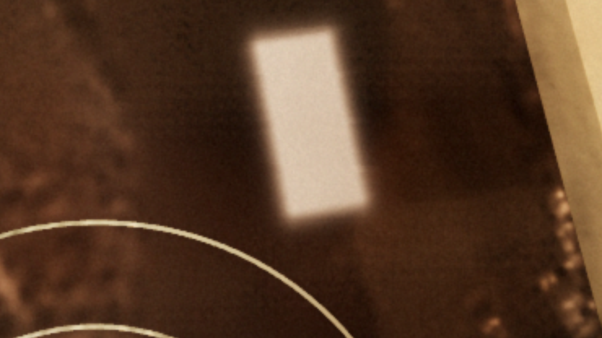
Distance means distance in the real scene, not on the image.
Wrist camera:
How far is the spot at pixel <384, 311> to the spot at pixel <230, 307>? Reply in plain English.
The segment joining the spot at pixel <384, 311> and the spot at pixel <230, 307> has a length of 0.021 m.

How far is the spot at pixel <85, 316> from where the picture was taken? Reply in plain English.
Judging by eye, the spot at pixel <85, 316> is 0.168 m from the camera.

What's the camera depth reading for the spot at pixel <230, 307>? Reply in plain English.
The range from the camera to the spot at pixel <230, 307> is 0.169 m.

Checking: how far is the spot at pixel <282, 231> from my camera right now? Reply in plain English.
Measured from the camera, the spot at pixel <282, 231> is 0.172 m away.

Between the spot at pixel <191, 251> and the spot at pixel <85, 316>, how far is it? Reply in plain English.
Between the spot at pixel <85, 316> and the spot at pixel <191, 251>, the distance is 0.017 m.

